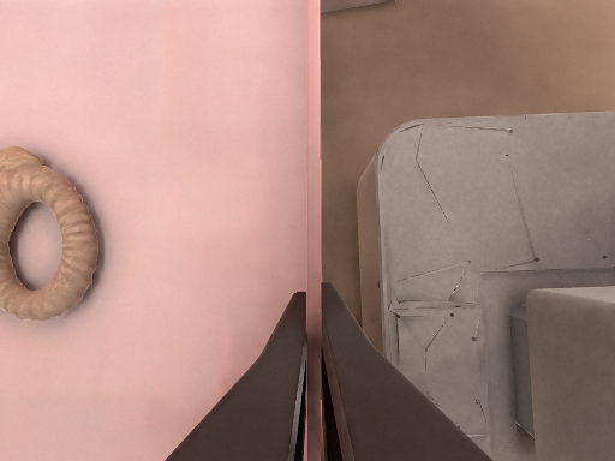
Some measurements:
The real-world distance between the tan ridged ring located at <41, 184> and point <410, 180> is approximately 32.4 cm.
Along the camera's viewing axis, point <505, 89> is 68.8 cm out.
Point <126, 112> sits 21.4 cm from the camera.
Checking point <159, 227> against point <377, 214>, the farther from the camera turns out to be point <377, 214>.
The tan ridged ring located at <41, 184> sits 19.3 cm from the camera.
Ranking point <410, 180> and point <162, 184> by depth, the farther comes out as point <410, 180>.
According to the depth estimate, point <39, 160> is 20.2 cm from the camera.
